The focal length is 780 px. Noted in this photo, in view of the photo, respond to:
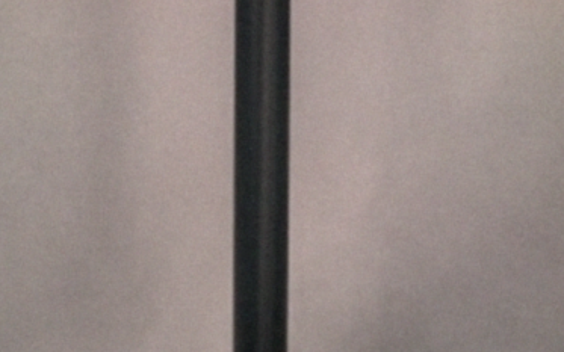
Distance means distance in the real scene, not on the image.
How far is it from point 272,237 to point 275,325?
0.013 meters

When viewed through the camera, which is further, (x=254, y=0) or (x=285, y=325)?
(x=285, y=325)

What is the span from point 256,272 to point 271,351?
0.039ft

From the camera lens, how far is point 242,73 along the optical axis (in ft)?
0.246

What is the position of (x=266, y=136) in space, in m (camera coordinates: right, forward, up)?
(-0.002, 0.078, 0.004)

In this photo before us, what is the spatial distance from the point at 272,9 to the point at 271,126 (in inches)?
0.46

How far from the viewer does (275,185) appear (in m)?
0.081

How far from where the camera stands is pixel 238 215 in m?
0.084

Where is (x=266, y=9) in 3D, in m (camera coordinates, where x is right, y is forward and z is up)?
(-0.001, 0.071, 0.015)

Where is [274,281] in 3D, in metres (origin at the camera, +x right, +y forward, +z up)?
(-0.001, 0.087, -0.012)

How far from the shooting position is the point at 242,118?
0.077 metres

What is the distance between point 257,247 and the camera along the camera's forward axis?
8.4 cm

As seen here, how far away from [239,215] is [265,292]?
0.010 m

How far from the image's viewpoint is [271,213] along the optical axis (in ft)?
0.270

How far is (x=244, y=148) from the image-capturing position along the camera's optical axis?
79mm

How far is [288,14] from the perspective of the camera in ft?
0.240

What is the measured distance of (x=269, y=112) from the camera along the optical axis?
0.076m
